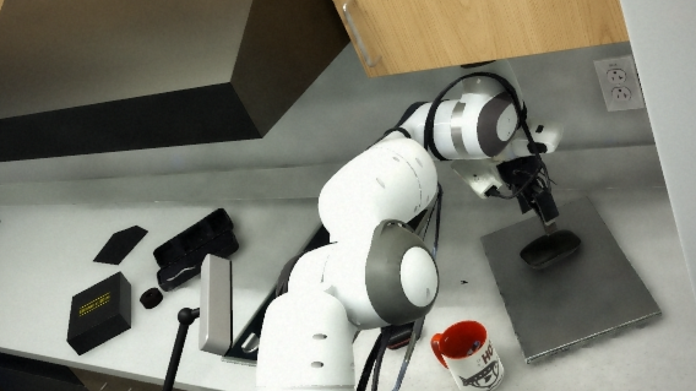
Okay, the black rounded block @ column 543, row 251 versus the open black case @ column 173, row 261: which one's closer to the camera?
=> black rounded block
How far does the camera sit from the grey rectangular slab @ column 610, row 283 (metres)? A rough figure will do.
=> 1.3
depth of the spot at column 76, row 358
[metres] A rough figure will do.
=> 1.9
In terms of distance from the camera, by what margin does the spot at column 58, row 161 exceed the spot at column 335, row 81 (metres)? A rough figure will do.
=> 0.9
Depth ordering question: the spot at column 631, row 70 in front of the spot at column 270, row 189 relative to the camera? Answer yes or no.
=> Yes
Give me the range from the camera to the spot at column 289, row 272. [metres] A rough figure will do.
=> 0.9
How far away from the viewer does the spot at column 178, row 347 sit (metres)? A rough figure will do.
=> 1.1
